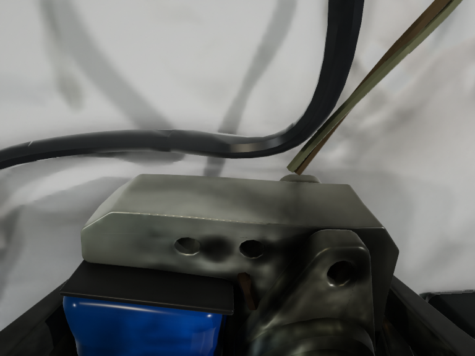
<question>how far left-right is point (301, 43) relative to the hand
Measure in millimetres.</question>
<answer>Right by 21 millimetres</answer>
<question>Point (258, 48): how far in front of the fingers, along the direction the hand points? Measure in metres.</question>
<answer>Approx. 0.024 metres</answer>
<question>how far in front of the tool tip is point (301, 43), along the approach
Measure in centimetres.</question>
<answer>Approx. 2.6 centimetres</answer>
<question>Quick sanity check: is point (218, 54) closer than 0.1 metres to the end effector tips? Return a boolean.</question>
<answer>True</answer>
